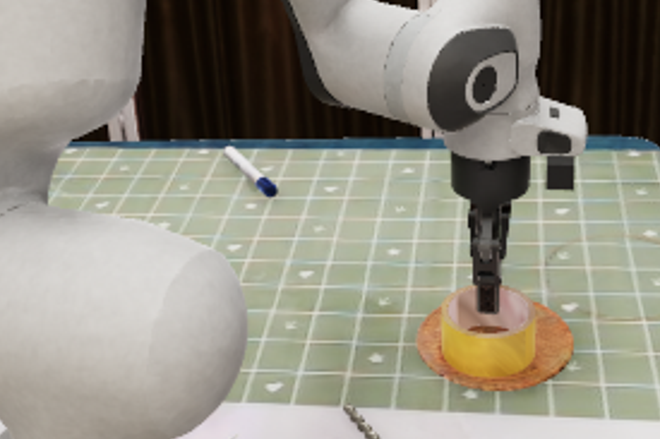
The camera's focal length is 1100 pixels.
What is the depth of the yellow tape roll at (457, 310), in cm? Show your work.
Real size ≈ 8.7 cm
Edges: (442, 331), (534, 331)
Size in pixels = 534 − 442 = 92 px
Distance = focal length × real size / size in pixels = 1100 × 8.7 / 92 = 104.0 cm
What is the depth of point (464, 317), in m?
1.110
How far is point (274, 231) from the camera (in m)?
1.329
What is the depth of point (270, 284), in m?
1.225
